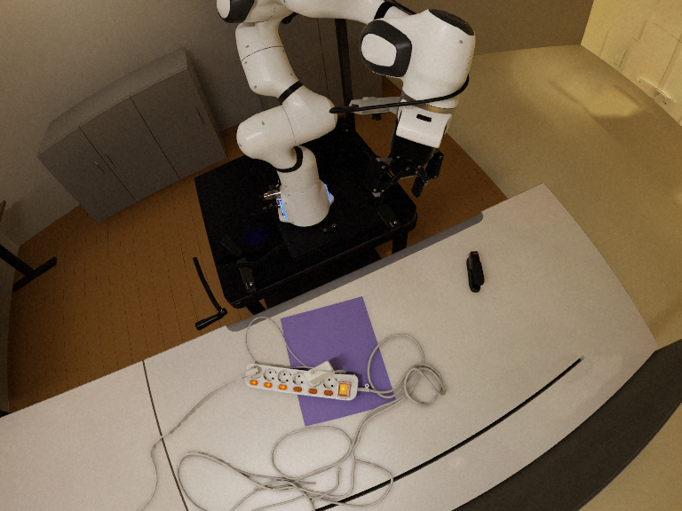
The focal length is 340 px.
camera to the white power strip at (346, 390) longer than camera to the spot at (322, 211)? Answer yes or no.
no

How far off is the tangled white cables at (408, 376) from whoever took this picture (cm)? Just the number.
84

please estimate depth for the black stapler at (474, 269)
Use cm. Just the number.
95

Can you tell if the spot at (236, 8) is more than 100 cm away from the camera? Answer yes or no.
no

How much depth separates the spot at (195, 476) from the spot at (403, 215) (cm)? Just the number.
30

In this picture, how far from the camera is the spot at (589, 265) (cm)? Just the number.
97

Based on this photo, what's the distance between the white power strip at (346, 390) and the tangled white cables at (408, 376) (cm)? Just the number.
17

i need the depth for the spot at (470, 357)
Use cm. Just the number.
87

